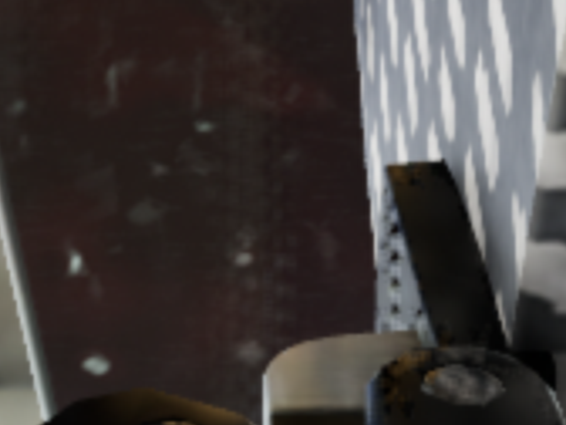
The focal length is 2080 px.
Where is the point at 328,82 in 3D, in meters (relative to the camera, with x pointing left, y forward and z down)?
(-0.012, 0.539, -0.034)

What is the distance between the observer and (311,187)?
1.841 feet

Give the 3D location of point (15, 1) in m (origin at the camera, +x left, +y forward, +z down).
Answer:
(0.068, 0.525, -0.053)

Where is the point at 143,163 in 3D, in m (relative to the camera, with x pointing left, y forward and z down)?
(0.038, 0.557, -0.013)

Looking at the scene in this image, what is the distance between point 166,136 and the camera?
0.551 m

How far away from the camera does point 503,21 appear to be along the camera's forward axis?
14.2cm

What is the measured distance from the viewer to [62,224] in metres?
0.571

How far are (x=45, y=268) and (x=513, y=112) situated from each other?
1.479 ft

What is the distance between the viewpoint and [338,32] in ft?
1.737

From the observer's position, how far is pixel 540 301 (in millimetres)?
135

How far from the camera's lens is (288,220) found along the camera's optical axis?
0.569m

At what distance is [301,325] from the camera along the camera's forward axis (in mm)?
593

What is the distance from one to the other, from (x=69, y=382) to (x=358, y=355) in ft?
1.548

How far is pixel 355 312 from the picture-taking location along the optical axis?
1.932 ft
